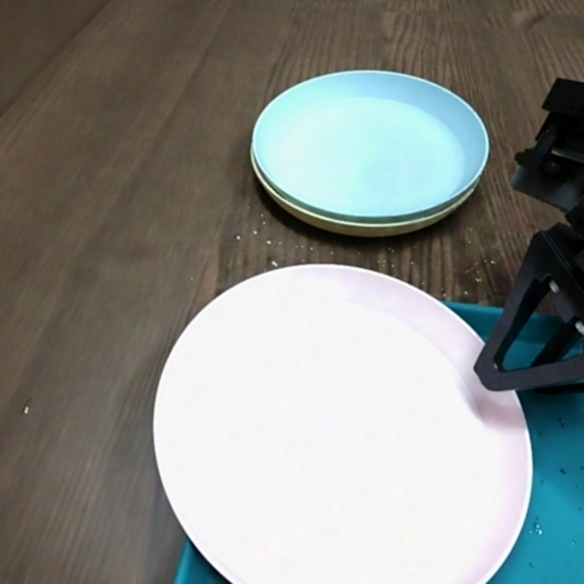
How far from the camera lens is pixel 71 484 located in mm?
258

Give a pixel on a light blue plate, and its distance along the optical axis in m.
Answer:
(407, 144), 0.413 m

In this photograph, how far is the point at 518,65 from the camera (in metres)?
0.536

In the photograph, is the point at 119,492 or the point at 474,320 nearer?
the point at 119,492

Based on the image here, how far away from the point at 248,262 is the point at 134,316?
8.6 centimetres

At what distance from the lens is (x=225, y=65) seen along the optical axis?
21.35 inches

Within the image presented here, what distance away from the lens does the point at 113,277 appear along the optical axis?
348 millimetres

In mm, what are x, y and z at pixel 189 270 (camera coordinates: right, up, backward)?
(-72, 15, -352)

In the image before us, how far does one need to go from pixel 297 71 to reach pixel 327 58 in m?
0.045

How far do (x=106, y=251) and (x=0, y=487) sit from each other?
17.0 cm

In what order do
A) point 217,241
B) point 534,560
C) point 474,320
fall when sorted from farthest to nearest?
point 217,241
point 474,320
point 534,560

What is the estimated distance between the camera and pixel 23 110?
487mm

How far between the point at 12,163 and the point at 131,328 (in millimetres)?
225

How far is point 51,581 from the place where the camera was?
0.230m

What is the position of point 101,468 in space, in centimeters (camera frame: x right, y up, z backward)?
(-10.0, -9.3, -26.3)

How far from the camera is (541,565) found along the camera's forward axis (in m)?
0.229

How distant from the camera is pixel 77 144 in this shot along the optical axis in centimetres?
45.0

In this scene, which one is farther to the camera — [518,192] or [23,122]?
[23,122]
